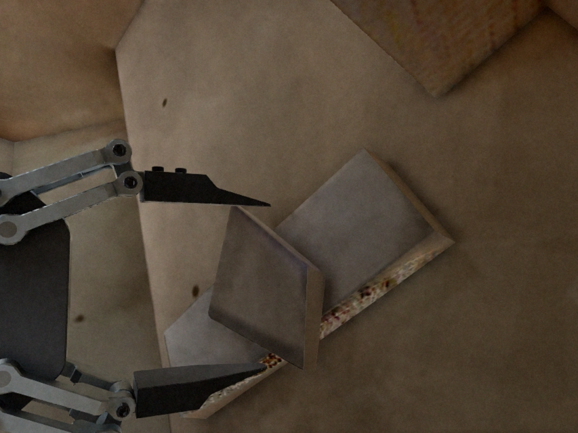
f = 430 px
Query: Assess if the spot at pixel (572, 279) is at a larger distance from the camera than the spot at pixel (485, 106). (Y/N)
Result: N.
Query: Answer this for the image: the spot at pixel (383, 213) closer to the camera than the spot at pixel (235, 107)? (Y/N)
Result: Y.
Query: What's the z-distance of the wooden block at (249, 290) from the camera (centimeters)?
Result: ~20.3 cm.
